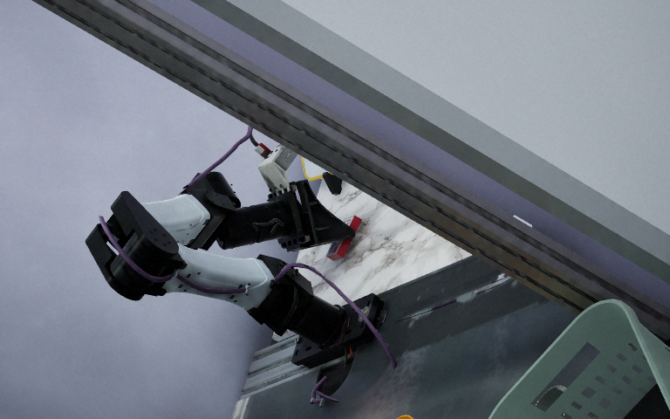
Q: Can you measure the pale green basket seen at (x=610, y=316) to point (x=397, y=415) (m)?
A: 0.77 m
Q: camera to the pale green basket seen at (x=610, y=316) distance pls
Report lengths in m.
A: 2.31 m
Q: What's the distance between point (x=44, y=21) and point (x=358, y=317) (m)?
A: 0.72 m
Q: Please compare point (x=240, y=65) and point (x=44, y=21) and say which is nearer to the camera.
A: point (x=240, y=65)
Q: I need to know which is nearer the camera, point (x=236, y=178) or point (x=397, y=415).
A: point (x=397, y=415)
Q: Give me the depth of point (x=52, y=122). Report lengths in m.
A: 3.47 m
